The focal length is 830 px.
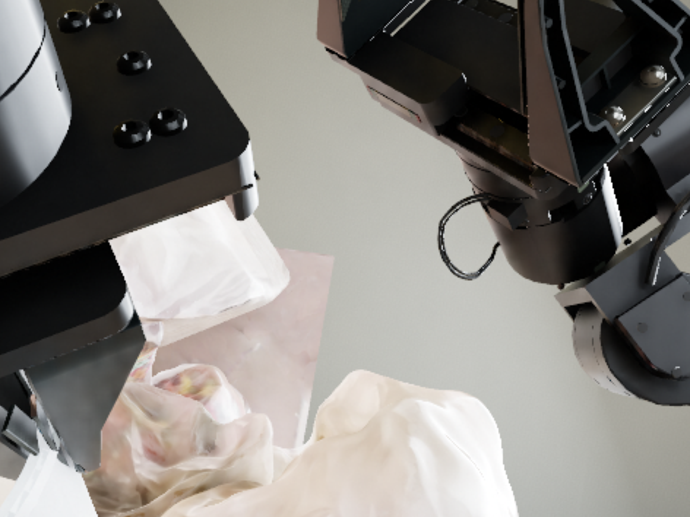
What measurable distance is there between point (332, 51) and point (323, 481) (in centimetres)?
35.0

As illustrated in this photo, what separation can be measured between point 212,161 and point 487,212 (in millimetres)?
268

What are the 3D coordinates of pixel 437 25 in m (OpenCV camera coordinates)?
(0.038, -0.096, 0.348)

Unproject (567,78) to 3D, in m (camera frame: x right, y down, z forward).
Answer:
(0.067, -0.054, 0.258)

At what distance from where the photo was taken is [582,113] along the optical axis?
261 mm

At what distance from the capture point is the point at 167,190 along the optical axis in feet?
0.400

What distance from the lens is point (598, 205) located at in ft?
1.216

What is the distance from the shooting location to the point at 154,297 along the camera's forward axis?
0.837m

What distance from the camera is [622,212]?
41.2 centimetres

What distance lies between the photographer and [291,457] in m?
0.849

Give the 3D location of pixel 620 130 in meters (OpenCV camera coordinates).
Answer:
(0.086, -0.040, 0.269)

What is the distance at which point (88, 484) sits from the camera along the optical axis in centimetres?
81.8

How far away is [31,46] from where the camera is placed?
11.7 centimetres

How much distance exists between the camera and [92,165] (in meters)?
0.124
